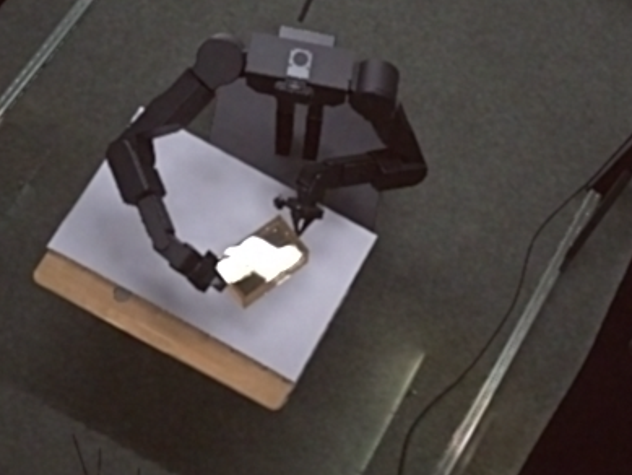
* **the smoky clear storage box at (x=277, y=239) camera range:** 2.6 m.
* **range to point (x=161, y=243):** 2.4 m.
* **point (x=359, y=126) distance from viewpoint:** 3.2 m.
